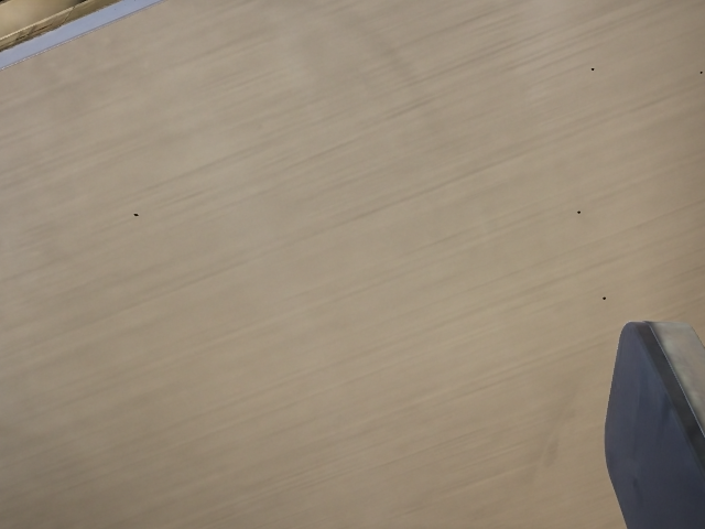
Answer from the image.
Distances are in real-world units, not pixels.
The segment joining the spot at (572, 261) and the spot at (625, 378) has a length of 13.0 inches.
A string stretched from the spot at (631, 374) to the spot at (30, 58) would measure 12.4 inches.
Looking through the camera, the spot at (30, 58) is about 14.5 inches away.
